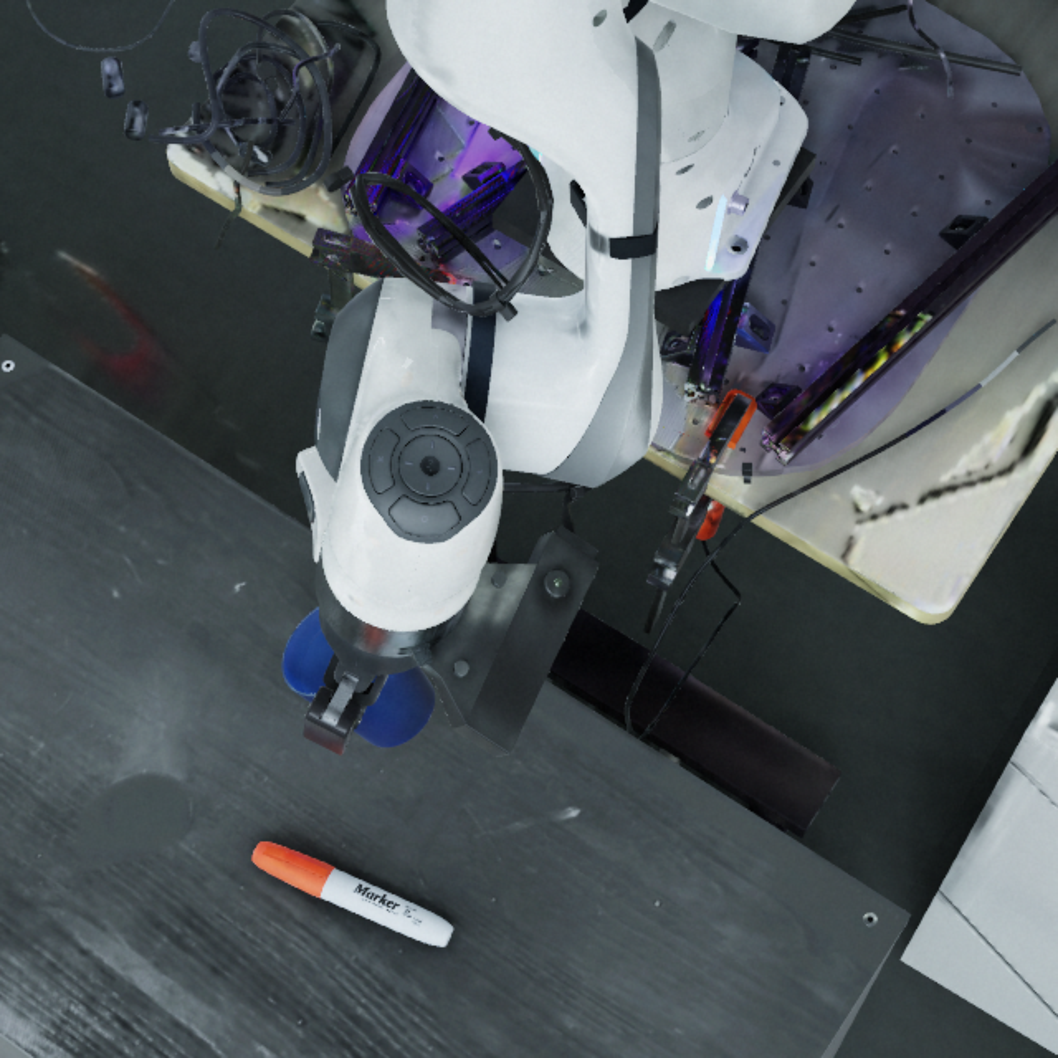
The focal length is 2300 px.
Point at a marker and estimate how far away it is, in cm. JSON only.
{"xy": [346, 890], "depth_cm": 145.9}
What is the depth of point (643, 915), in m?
1.472
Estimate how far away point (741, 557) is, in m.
2.429
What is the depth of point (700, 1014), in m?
1.443
